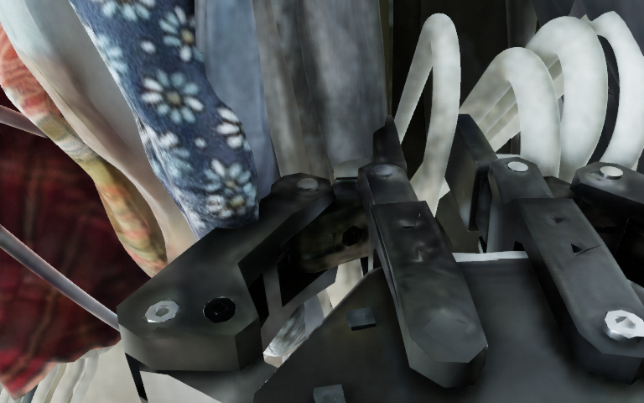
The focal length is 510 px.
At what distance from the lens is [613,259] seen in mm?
88

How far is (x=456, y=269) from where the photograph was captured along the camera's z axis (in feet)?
0.285

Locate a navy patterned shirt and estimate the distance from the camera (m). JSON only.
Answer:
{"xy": [132, 38], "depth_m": 0.091}

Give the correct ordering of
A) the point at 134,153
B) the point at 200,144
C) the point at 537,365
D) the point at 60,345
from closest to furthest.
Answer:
the point at 537,365, the point at 200,144, the point at 134,153, the point at 60,345

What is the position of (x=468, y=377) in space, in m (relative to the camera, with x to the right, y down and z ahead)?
(0.020, 0.024, 0.072)

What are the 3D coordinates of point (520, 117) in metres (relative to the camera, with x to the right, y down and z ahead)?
(0.052, -0.022, 0.136)

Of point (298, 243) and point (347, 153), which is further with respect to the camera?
point (347, 153)

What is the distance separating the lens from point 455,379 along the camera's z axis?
7.1cm

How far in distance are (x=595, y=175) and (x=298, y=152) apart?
7.5cm

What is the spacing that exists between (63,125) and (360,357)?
13.6 cm

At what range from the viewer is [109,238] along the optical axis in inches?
13.41

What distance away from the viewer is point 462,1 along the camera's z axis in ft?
1.121

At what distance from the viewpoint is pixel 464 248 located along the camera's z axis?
373 mm

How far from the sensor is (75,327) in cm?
32.9

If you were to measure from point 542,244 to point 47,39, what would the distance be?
11.7cm

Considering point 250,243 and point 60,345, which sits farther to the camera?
point 60,345

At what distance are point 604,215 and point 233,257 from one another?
8.4 centimetres

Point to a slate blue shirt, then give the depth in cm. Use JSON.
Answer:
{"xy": [233, 32], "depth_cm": 10.3}

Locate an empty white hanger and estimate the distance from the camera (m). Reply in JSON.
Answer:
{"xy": [442, 129], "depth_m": 0.141}

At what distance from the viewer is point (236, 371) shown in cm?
8.6
